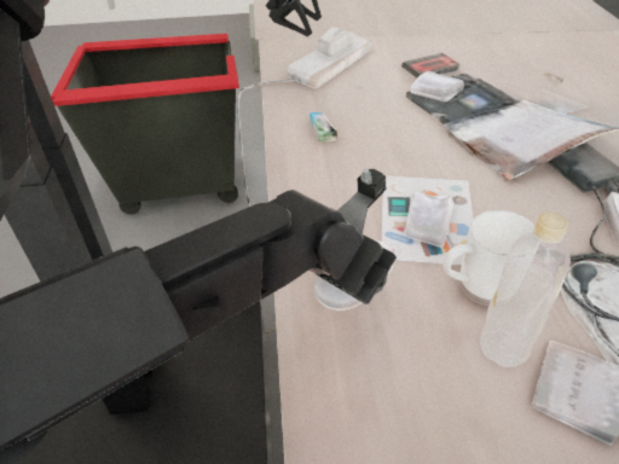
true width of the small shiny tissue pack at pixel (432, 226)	67 mm.
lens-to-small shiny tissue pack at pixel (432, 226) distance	840 mm.
